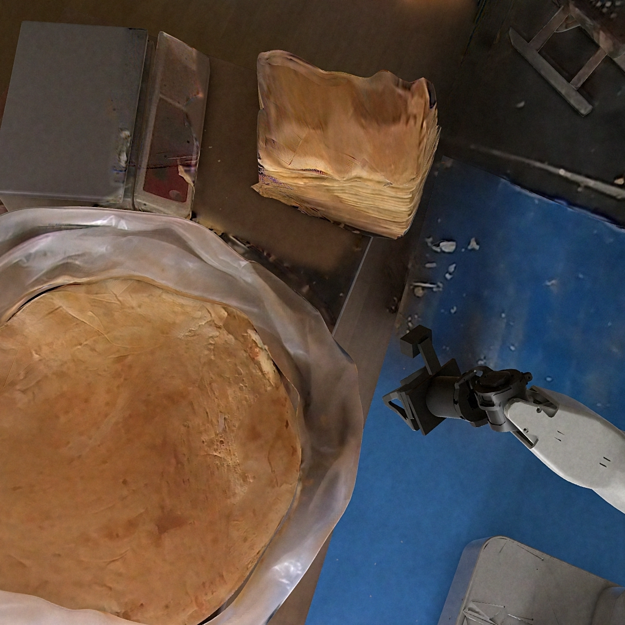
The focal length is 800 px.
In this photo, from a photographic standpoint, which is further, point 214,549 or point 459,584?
point 459,584

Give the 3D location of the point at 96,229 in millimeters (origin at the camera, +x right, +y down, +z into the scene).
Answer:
(-339, -130, 1255)

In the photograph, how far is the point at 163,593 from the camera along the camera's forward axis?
3.915ft

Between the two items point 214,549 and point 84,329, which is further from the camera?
point 84,329

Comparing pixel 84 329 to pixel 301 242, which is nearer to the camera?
pixel 84 329

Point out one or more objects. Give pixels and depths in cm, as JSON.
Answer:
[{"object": "scale pan", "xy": [46, 120], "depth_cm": 137.7}, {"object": "folded flatbread", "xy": [329, 143], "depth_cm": 132.7}]

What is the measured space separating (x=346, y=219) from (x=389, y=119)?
0.630ft

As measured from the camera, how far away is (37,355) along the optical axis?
4.270 ft

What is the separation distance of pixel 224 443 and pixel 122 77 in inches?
26.31

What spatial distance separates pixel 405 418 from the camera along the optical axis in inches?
45.31

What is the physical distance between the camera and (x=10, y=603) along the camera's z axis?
3.700ft

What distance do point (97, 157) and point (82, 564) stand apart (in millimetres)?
662

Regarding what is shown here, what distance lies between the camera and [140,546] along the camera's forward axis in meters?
1.21

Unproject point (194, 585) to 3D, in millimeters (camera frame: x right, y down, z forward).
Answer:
(-177, 410, 1199)

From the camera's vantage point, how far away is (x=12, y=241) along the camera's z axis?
1.27 m

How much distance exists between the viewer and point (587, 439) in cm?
100.2

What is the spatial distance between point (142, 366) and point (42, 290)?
23.5 cm

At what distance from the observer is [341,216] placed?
1.42 metres
